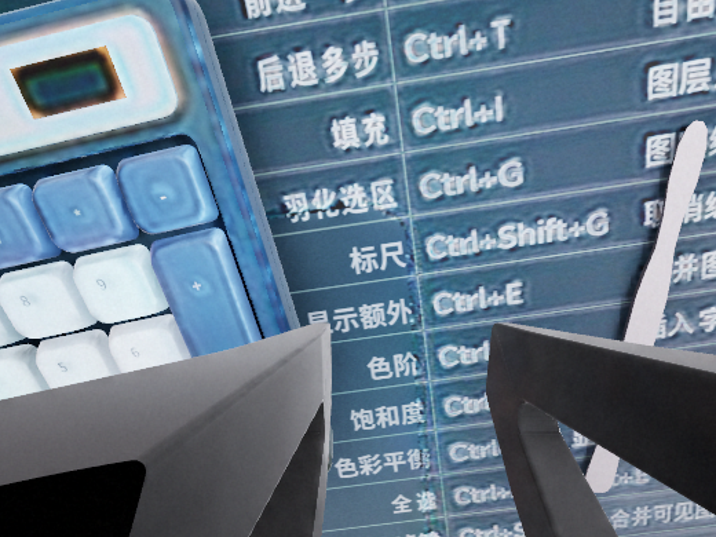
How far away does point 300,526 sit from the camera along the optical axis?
5.3 centimetres

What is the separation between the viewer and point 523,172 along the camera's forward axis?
4.66 inches

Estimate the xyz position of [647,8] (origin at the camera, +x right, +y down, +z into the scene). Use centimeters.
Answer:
(7.3, -6.5, 10.7)

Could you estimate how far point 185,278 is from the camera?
3.90 inches

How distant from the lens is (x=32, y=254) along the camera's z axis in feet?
0.31

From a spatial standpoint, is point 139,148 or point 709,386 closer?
point 709,386

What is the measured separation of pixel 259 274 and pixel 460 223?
0.190 feet

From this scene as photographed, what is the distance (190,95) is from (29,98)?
0.03m

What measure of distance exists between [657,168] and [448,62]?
0.07 m

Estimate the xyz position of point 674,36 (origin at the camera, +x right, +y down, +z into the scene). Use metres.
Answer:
(0.080, -0.059, 0.109)

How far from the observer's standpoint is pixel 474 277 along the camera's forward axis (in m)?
0.13

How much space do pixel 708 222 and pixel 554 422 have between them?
0.328ft

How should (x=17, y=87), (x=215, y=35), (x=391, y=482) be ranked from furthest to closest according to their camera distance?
1. (x=391, y=482)
2. (x=215, y=35)
3. (x=17, y=87)

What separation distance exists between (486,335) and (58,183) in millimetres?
117

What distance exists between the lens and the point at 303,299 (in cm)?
12.9

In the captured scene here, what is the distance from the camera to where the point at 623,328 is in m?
0.13

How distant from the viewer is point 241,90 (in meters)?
0.11

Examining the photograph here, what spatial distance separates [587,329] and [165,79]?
0.428 ft

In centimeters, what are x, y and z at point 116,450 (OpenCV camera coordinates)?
(-0.9, 0.7, 1.6)

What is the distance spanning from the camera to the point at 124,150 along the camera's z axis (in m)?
0.10

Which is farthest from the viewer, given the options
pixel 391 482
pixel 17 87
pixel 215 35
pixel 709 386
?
pixel 391 482

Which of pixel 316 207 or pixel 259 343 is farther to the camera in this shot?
pixel 316 207

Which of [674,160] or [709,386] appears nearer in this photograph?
[709,386]
